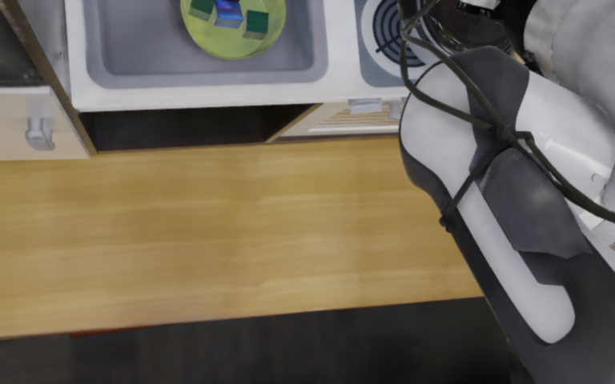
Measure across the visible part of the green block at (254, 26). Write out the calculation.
Actual size ~ 3.3 cm
Edges: (253, 39), (257, 11)
Size in pixels = sqrt((257 - 253)**2 + (39 - 11)**2) = 28 px
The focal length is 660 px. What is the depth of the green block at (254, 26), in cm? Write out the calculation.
Depth = focal length * actual size / size in pixels = 660 * 3.3 / 28 = 77.8 cm
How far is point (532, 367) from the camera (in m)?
0.303
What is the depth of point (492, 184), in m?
0.353
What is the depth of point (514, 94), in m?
0.391
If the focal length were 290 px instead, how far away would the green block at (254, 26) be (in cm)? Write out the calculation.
Depth = focal length * actual size / size in pixels = 290 * 3.3 / 28 = 34.2 cm
